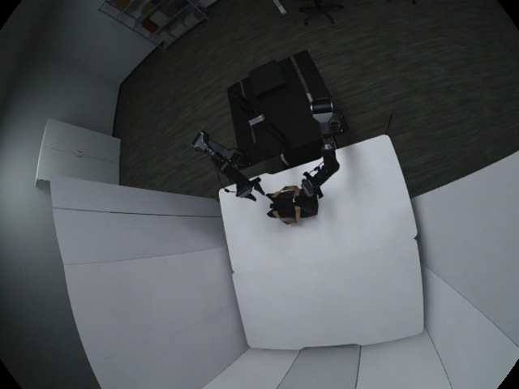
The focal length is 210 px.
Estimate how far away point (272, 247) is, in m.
1.281
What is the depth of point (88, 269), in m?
0.610
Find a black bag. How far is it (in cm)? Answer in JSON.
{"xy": [286, 207], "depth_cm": 107.7}
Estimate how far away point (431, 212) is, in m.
0.734
